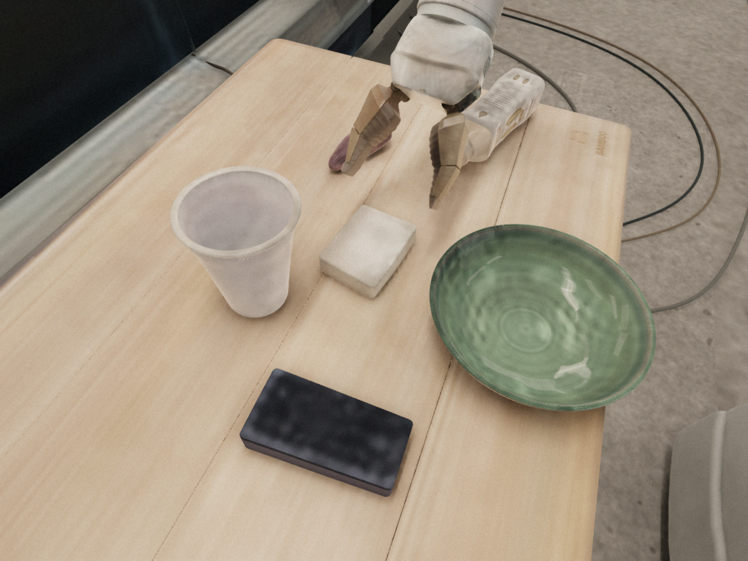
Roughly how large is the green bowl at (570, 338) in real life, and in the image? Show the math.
True span ≈ 20.4 cm
Edges: (436, 265), (648, 371)
Apparent span = √((648 − 436)² + (371 − 265)²) = 237 px
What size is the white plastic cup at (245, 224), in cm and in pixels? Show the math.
True span ≈ 12.0 cm
Edges: (205, 173), (288, 280)
Apparent span = √((288 − 205)² + (280 − 173)²) = 135 px
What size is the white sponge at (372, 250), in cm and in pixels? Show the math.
True span ≈ 7.5 cm
Edges: (340, 229), (397, 267)
Apparent span = √((397 − 340)² + (267 − 229)²) = 69 px
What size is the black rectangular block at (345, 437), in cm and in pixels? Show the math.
True span ≈ 12.8 cm
Edges: (254, 405), (402, 457)
Apparent span = √((402 − 254)² + (457 − 405)²) = 157 px
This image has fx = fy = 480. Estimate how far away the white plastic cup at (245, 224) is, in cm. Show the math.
Depth = focal length × true span ÷ apparent span = 480 × 12.0 ÷ 135 = 42.7 cm
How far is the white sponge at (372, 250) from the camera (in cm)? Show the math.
Depth = focal length × true span ÷ apparent span = 480 × 7.5 ÷ 69 = 52.2 cm
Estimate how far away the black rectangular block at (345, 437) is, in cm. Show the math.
Depth = focal length × true span ÷ apparent span = 480 × 12.8 ÷ 157 = 39.1 cm
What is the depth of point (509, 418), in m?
0.426
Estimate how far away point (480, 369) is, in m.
0.426
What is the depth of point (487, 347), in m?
0.457
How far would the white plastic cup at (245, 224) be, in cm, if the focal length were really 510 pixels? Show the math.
Depth = focal length × true span ÷ apparent span = 510 × 12.0 ÷ 135 = 45.3 cm
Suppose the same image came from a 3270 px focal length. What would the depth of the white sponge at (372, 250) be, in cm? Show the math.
Depth = focal length × true span ÷ apparent span = 3270 × 7.5 ÷ 69 = 355.4 cm
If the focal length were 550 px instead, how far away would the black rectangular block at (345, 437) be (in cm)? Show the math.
Depth = focal length × true span ÷ apparent span = 550 × 12.8 ÷ 157 = 44.8 cm
